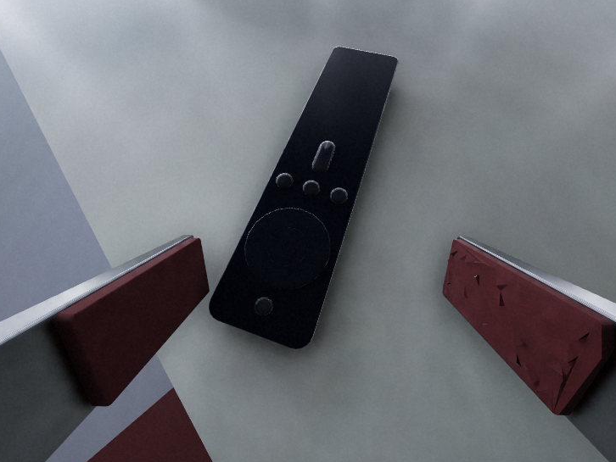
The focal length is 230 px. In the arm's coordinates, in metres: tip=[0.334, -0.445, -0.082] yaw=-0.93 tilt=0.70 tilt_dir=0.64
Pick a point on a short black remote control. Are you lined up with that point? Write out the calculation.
Short black remote control: pixel (343, 102)
Where the gripper would land if lowered straight down: (323, 273)
Error right in the picture ≈ 0.010 m
Error up in the picture ≈ 0.080 m
Picture right, in the arm's axes = (cos(yaw), sin(yaw)) = (cos(-0.93), sin(-0.93)) = (0.598, -0.802)
Picture up, in the arm's axes = (-sin(yaw), cos(yaw)) = (0.802, 0.598)
Move = error right × picture right + error up × picture up = 0.010 × (0.598, -0.802) + 0.080 × (0.802, 0.598) = (0.070, 0.040) m
Goal = tip + move = (0.334, -0.445) + (0.070, 0.040) = (0.404, -0.405) m
Length of the move = √(0.070² + 0.040²) = 0.081 m
Lined up (within 0.02 m)? 0.081 ≥ 0.02, so no
